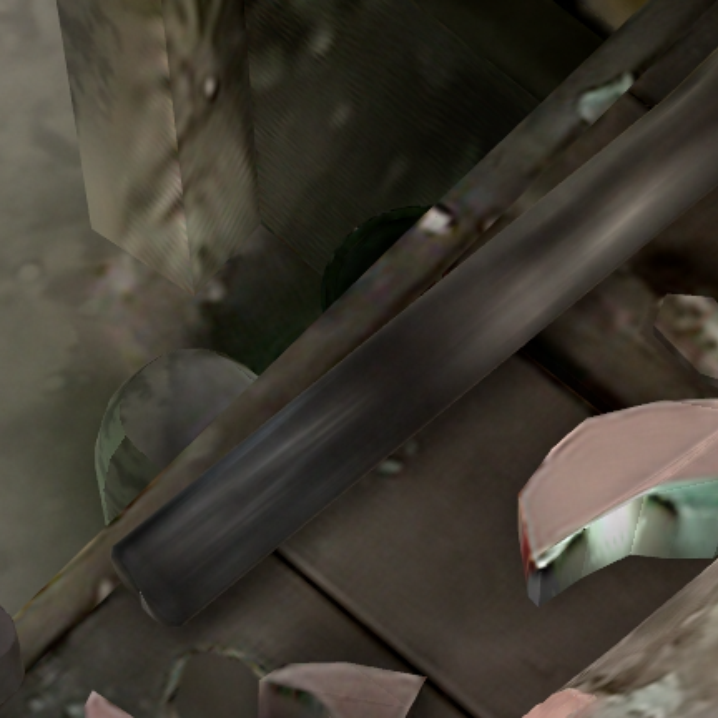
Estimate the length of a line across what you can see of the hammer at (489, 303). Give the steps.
Physical size ≈ 2.7 cm
Edges: (457, 266), (523, 343)
Size in pixels = √((523 - 457)² + (343 - 266)²) = 101 px
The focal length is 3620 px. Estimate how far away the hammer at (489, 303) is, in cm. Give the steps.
Distance = focal length × physical size / size in pixels = 3620 × 2.7 / 101 = 96.8 cm
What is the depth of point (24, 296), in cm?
188.0
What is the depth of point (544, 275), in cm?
96.5
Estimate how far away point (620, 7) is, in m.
1.520
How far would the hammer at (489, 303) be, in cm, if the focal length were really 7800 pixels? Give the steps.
Distance = focal length × physical size / size in pixels = 7800 × 2.7 / 101 = 208.5 cm
